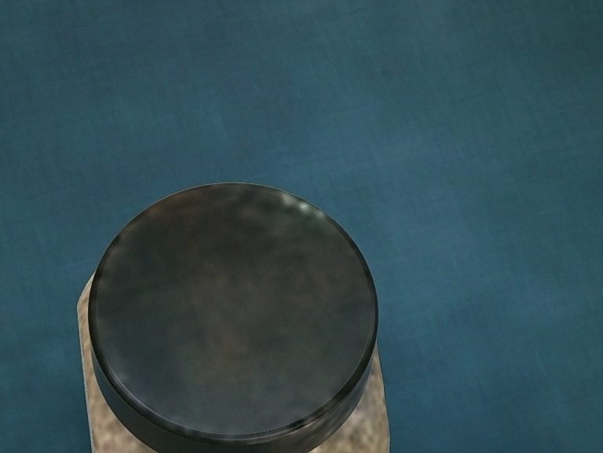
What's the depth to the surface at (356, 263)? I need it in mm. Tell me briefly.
Approximately 553 mm.
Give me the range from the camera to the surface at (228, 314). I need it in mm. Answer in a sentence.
Its depth is about 546 mm.
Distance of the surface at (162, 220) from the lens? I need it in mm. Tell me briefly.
556 mm, roughly.
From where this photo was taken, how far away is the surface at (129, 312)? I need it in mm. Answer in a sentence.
That's 545 mm.
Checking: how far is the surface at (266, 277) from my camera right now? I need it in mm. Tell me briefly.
551 mm or so.
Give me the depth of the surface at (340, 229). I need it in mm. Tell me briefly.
Maybe 557 mm.
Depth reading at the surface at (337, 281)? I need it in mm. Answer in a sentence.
The depth is 551 mm.
